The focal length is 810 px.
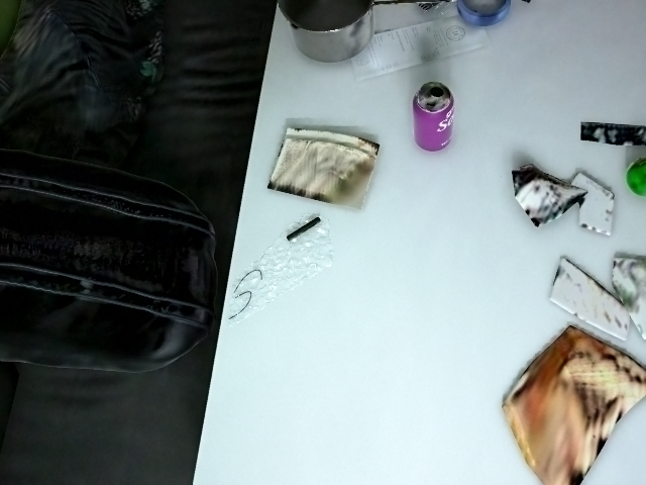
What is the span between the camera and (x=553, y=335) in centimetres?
121.0

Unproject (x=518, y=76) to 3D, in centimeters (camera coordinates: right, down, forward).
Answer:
(33.9, -28.8, 139.9)

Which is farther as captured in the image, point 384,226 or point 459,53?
point 459,53

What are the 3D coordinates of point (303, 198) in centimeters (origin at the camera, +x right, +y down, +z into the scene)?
(-3.3, -7.4, 135.3)

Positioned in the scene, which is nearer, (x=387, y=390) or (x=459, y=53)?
(x=387, y=390)

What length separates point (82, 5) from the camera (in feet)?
5.33

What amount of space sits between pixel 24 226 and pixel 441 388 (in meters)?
0.68

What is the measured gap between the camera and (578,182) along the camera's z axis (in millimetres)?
1295

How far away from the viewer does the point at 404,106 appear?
140.2cm

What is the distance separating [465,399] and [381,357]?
0.14m

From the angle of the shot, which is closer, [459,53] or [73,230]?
[73,230]

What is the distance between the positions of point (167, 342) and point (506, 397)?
55.0cm

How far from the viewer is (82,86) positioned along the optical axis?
1.58m

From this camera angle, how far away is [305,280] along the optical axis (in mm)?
1294

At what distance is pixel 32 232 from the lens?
1250mm

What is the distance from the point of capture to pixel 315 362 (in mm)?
1238

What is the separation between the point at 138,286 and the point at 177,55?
2.174 ft
